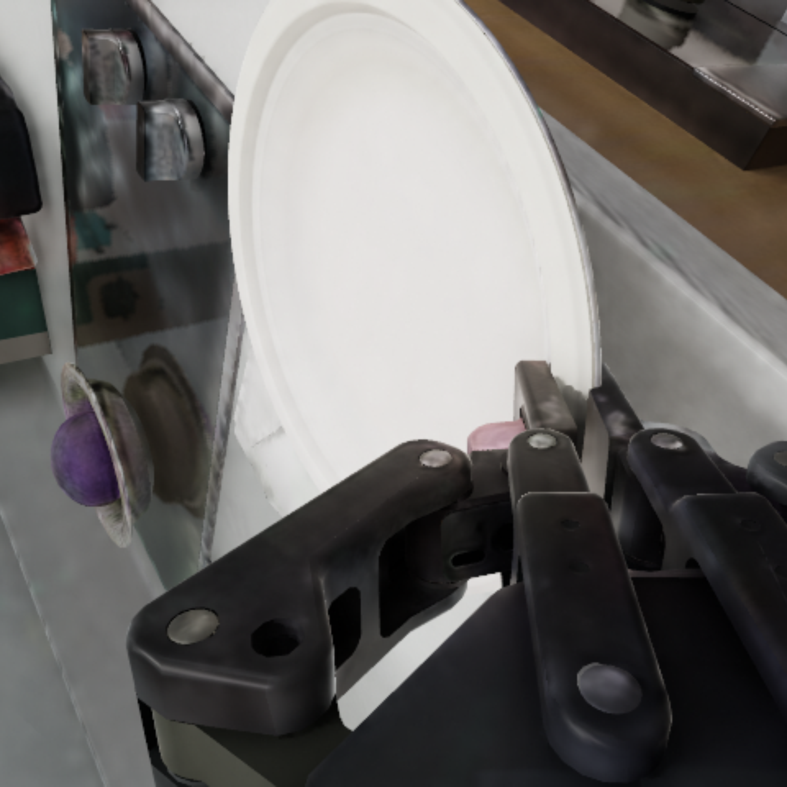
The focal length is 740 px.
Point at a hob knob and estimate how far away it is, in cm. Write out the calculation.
Position in the image: (115, 51)
Endpoints: (81, 66), (145, 66)
Apparent size = 145 − 81 = 64 px
True size ≈ 3.5 cm
Distance = focal length × true size ÷ apparent size = 740 × 3.5 ÷ 64 = 40.5 cm
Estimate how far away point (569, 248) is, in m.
0.144
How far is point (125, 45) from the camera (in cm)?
40.3
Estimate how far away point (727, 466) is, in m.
0.128
